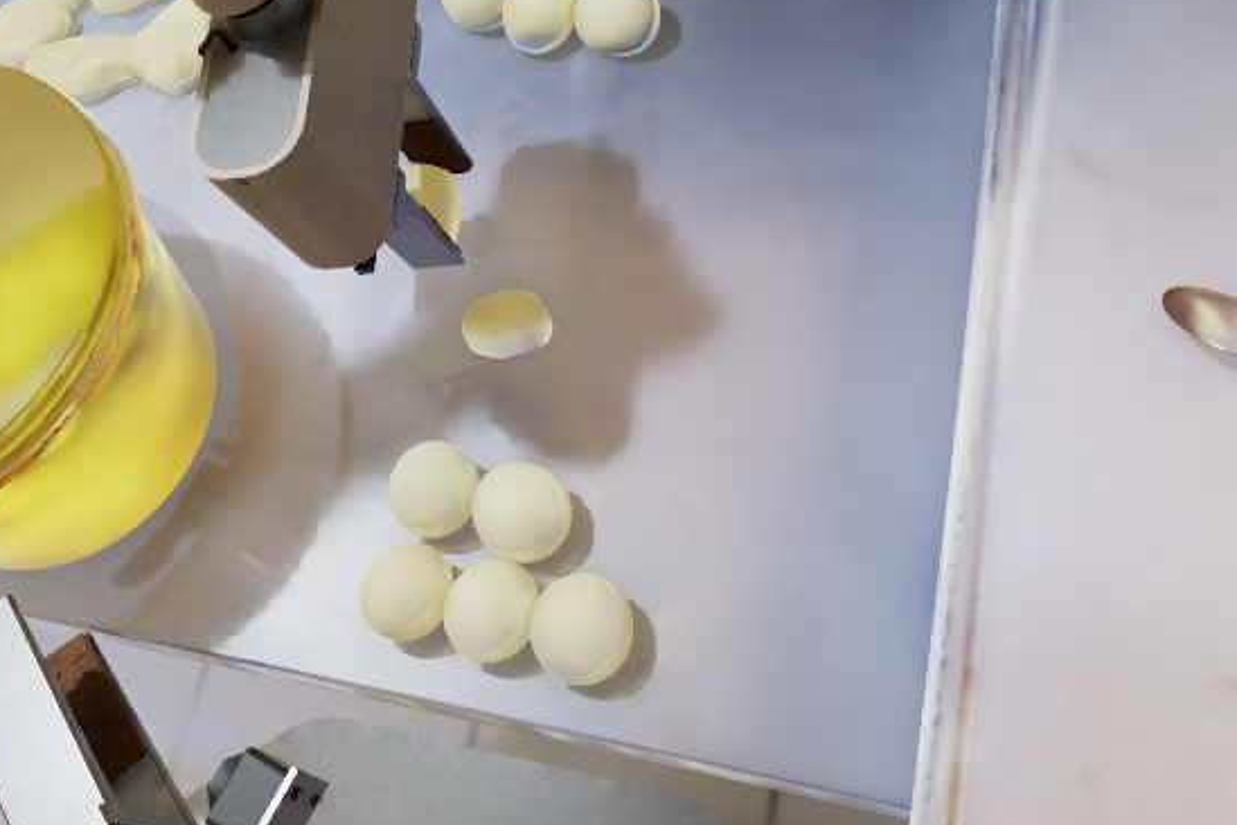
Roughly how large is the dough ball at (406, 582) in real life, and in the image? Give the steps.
True size ≈ 4.3 cm
Edge pixels: (391, 639), (417, 543)
Size in pixels = √((417 − 391)² + (639 − 543)²) = 99 px
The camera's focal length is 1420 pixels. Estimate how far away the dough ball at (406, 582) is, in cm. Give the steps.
Distance = focal length × true size / size in pixels = 1420 × 4.3 / 99 = 61.7 cm
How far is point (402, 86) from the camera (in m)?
0.601
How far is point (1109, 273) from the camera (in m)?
0.549
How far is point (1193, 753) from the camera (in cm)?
46.4
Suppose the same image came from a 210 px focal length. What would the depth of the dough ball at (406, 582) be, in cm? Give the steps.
Distance = focal length × true size / size in pixels = 210 × 4.3 / 99 = 9.1 cm
